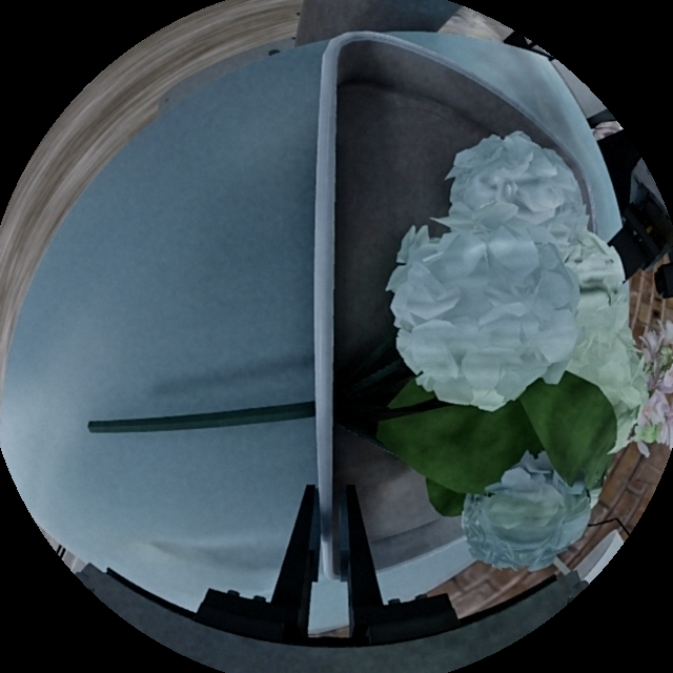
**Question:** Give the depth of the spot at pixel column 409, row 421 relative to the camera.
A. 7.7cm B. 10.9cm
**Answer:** A.

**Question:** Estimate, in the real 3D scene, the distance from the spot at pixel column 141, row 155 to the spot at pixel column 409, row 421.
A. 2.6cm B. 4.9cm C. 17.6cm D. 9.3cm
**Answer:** C.

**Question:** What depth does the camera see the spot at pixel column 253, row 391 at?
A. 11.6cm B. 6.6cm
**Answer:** A.

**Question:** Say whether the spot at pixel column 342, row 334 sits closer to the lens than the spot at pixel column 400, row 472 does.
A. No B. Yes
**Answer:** B.

